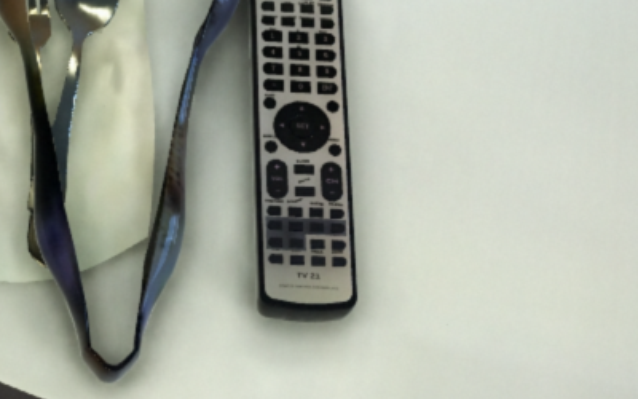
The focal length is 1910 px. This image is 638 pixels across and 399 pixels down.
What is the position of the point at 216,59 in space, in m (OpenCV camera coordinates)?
(-0.054, -0.074, 1.008)

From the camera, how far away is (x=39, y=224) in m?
0.920

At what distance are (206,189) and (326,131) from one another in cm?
6.8

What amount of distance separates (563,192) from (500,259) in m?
0.055

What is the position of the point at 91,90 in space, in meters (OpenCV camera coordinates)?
(-0.118, -0.057, 0.985)

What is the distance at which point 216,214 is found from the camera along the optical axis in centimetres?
96.9

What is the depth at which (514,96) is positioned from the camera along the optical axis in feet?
3.388

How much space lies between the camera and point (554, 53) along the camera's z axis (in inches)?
41.32

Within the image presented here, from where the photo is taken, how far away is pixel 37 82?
946 millimetres

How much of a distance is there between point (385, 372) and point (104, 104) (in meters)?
0.199

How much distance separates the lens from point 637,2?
107.5 cm

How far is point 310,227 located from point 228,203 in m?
0.050

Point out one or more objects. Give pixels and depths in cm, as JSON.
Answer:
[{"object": "fork", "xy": [40, 19], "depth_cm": 99.6}, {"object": "remote control", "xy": [310, 18], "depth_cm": 100.5}]

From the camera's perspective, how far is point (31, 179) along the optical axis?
0.955 metres

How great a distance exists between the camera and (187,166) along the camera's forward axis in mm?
978
